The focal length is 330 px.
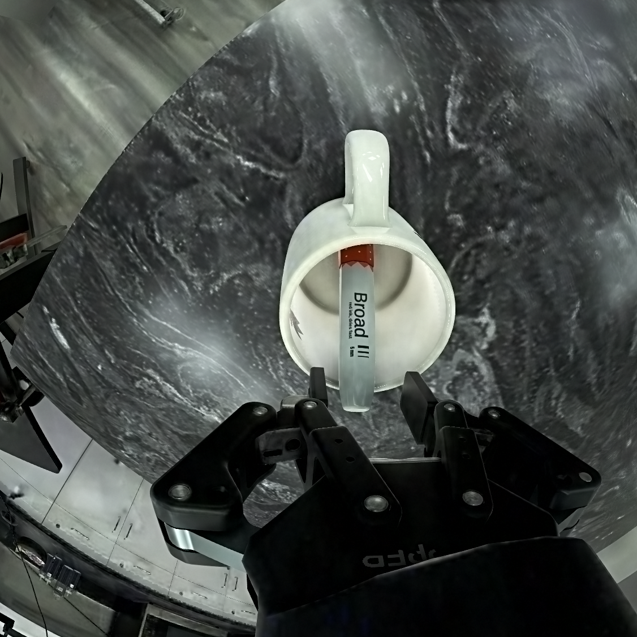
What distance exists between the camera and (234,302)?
271mm

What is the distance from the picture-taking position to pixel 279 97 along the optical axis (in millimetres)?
197

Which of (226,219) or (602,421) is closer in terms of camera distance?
(226,219)

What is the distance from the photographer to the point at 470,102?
19.3 cm

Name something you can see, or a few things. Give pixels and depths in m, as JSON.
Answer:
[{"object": "marker", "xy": [351, 296], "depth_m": 0.188}]

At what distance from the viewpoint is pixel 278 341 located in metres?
0.288

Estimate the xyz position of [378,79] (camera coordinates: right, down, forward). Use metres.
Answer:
(0.043, -0.168, 0.190)

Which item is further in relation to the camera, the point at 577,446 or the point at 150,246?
the point at 577,446

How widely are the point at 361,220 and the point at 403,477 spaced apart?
110mm

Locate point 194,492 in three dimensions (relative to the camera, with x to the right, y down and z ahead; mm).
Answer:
(-31, 43, 71)

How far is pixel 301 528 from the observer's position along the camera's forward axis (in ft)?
0.218

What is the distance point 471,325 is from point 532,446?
19.7 centimetres

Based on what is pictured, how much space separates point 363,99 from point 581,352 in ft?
1.111

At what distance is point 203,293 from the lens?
26.7 cm

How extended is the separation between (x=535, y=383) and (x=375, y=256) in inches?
9.39

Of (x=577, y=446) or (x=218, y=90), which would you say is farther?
(x=577, y=446)

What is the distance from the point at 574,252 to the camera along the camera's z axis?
0.242 m

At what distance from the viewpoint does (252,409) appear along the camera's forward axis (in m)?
0.114
